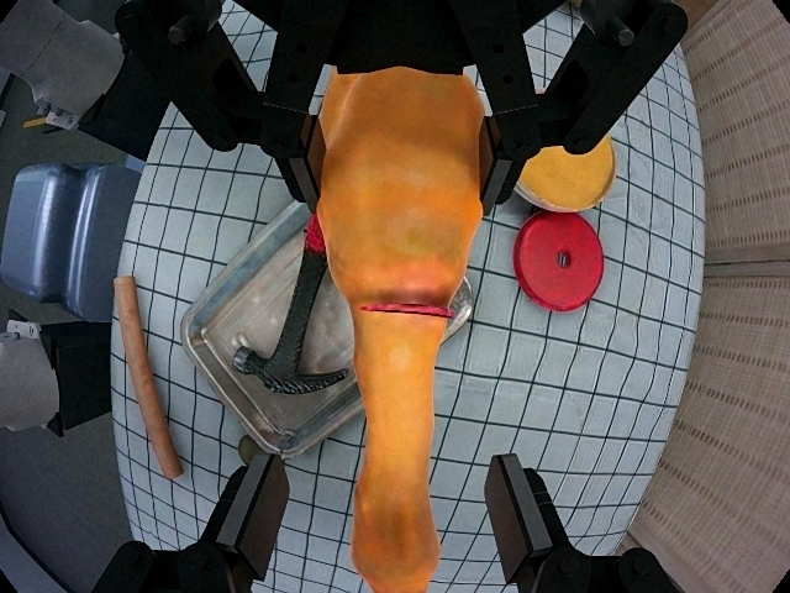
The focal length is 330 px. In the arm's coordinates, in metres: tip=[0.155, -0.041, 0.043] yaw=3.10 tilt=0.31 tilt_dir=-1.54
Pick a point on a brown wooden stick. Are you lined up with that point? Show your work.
Brown wooden stick: pixel (122, 293)
Going straight down, the gripper lands at: (387, 453)
Offset right in the picture ≈ -0.300 m
Offset up in the picture ≈ 0.058 m
Picture right, in the arm's axes = (cos(yaw), sin(yaw)) = (cos(3.10), sin(3.10)) = (-0.999, 0.042)
Picture up, in the arm's axes = (-sin(yaw), cos(yaw)) = (-0.042, -0.999)
Move = offset right · picture right + offset up · picture up = -0.300 · (-0.999, 0.042) + 0.058 · (-0.042, -0.999) = (0.297, -0.071) m
Target = tip + move = (0.155, -0.041) + (0.297, -0.071) = (0.452, -0.112) m
Length of the move = √(0.297² + (-0.071)²) = 0.305 m
Lined up (within 0.02 m)? 0.305 ≥ 0.02, so no
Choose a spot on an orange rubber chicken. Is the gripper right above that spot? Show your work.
Orange rubber chicken: pixel (394, 168)
Going straight down, the gripper lands at: (387, 453)
Offset right in the picture ≈ 0.003 m
Offset up in the picture ≈ 0.098 m
Picture right, in the arm's axes = (cos(yaw), sin(yaw)) = (cos(3.10), sin(3.10)) = (-0.999, 0.042)
Picture up, in the arm's axes = (-sin(yaw), cos(yaw)) = (-0.042, -0.999)
Move = offset right · picture right + offset up · picture up = 0.003 · (-0.999, 0.042) + 0.098 · (-0.042, -0.999) = (-0.007, -0.098) m
Target = tip + move = (0.155, -0.041) + (-0.007, -0.098) = (0.148, -0.139) m
Length of the move = √((-0.007)² + (-0.098)²) = 0.098 m
Lined up (within 0.02 m)? 0.098 ≥ 0.02, so no
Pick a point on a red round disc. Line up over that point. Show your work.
Red round disc: pixel (544, 231)
Going straight down, the gripper lands at: (387, 453)
Offset right in the picture ≈ 0.134 m
Offset up in the picture ≈ 0.112 m
Picture right, in the arm's axes = (cos(yaw), sin(yaw)) = (cos(3.10), sin(3.10)) = (-0.999, 0.042)
Picture up, in the arm's axes = (-sin(yaw), cos(yaw)) = (-0.042, -0.999)
Move = offset right · picture right + offset up · picture up = 0.134 · (-0.999, 0.042) + 0.112 · (-0.042, -0.999) = (-0.139, -0.106) m
Target = tip + move = (0.155, -0.041) + (-0.139, -0.106) = (0.016, -0.147) m
Length of the move = √((-0.139)² + (-0.106)²) = 0.175 m
Lined up to begin with (within 0.02 m)? 0.175 ≥ 0.02, so no
